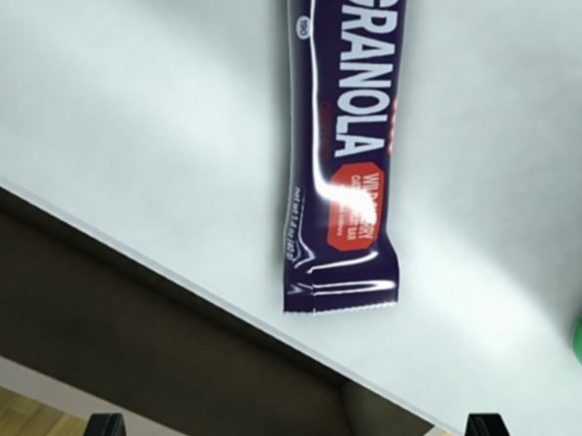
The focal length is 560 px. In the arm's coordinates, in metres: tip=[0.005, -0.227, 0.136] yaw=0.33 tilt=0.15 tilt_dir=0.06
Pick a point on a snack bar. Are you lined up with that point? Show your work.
Snack bar: at (355, 28)
Where the gripper would land: (258, 234)
Gap right in the picture ≈ 0.030 m
Gap up in the picture ≈ 0.082 m
Picture right, in the arm's axes = (cos(yaw), sin(yaw)) = (cos(0.33), sin(0.33)) = (0.946, 0.324)
Picture up, in the arm's axes = (-sin(yaw), cos(yaw)) = (-0.324, 0.946)
Move = gap right × picture right + gap up × picture up = 0.030 × (0.946, 0.324) + 0.082 × (-0.324, 0.946) = (0.002, 0.087) m
Goal = tip + move = (0.005, -0.227) + (0.002, 0.087) = (0.007, -0.140) m
Distance to move = √(0.002² + 0.087²) = 0.087 m
Lined up (within 0.02 m)? 0.087 ≥ 0.02, so no
